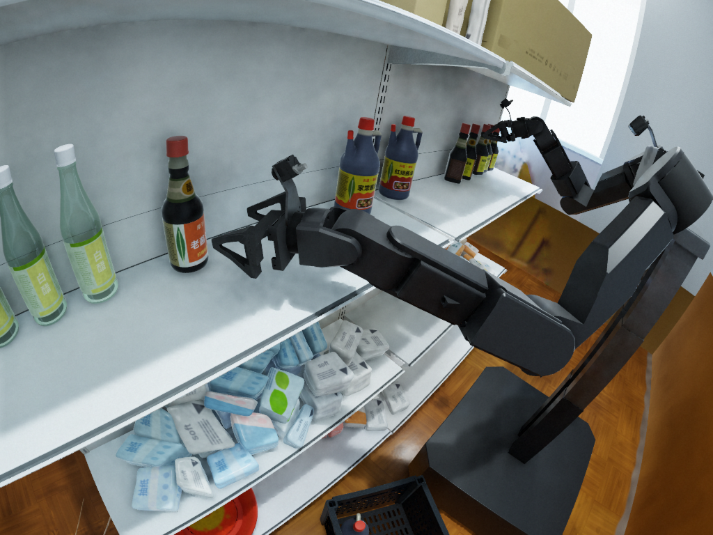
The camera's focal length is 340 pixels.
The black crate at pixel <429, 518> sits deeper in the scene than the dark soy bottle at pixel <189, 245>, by 32.9 cm.
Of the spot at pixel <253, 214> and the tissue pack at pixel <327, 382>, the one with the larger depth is the tissue pack at pixel <327, 382>.
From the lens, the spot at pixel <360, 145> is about 66.2 cm away.
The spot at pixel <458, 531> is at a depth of 93.8 cm.
